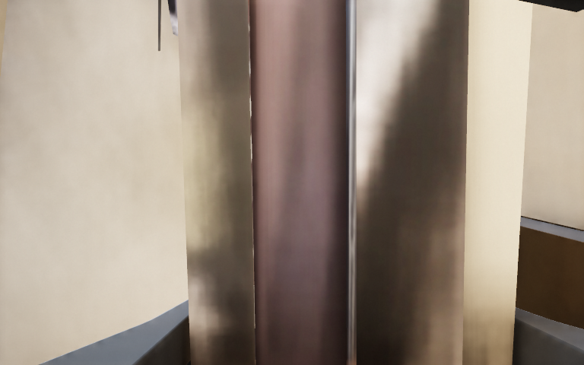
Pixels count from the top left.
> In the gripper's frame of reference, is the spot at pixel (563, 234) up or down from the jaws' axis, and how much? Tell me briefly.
Estimate: 0.013 m up.
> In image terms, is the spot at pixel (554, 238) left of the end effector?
no
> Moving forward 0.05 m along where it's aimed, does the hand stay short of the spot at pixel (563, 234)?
no
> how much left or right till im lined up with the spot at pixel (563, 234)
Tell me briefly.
0.072 m right, approximately.
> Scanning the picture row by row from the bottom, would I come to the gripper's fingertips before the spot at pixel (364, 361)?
No.
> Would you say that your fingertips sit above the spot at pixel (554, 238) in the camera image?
No.
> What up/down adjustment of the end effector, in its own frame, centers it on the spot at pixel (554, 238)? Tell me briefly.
It's 0.013 m up.
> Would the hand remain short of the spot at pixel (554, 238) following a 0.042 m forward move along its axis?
no
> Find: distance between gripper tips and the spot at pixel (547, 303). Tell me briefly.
roughly 0.068 m
